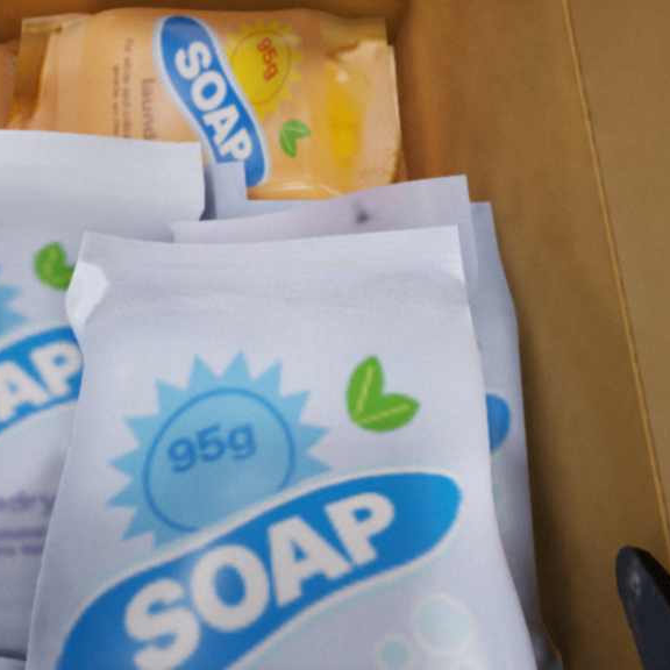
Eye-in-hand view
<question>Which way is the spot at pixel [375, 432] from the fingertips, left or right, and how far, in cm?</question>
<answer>right: 1.3</answer>
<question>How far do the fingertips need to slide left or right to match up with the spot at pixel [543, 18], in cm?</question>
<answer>right: 5.2</answer>
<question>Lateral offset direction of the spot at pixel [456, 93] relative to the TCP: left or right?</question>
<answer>right</answer>
